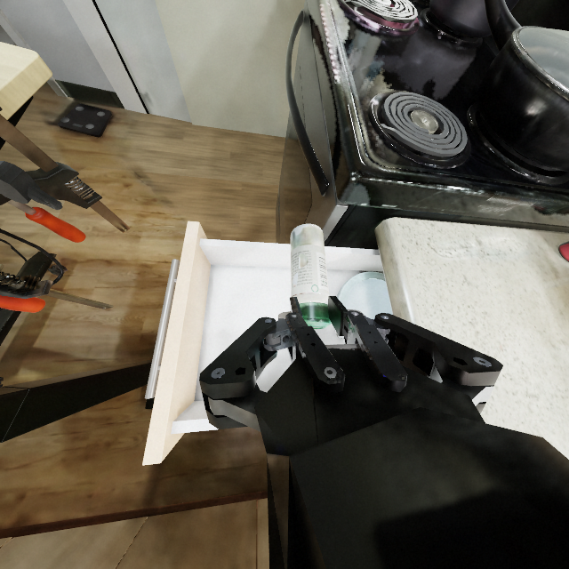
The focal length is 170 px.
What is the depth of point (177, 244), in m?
1.099
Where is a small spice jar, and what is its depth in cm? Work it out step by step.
Position in the image: (312, 276)
Edge pixels: (290, 263), (326, 263)
Size in pixels = 326 - 290 = 36 px
Real size ≈ 3.8 cm
Depth = focal length · real size / size in pixels = 170 · 3.8 / 36 = 17.9 cm
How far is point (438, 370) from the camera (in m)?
0.084
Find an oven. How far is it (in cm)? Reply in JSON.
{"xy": [319, 208], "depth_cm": 33.5}
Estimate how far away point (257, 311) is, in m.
0.330
